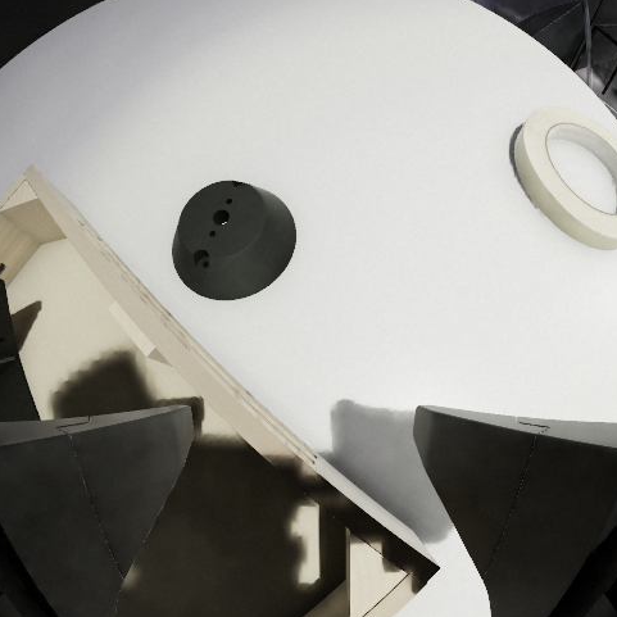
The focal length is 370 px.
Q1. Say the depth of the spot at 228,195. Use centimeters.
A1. 18.7 centimeters.

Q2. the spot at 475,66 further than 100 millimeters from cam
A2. Yes.

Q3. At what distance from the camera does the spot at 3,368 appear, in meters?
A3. 0.182 meters.

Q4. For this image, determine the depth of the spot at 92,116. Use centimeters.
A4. 25.6 centimeters.

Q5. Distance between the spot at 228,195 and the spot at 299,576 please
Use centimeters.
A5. 19.8 centimeters.

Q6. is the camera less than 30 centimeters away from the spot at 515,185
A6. Yes.

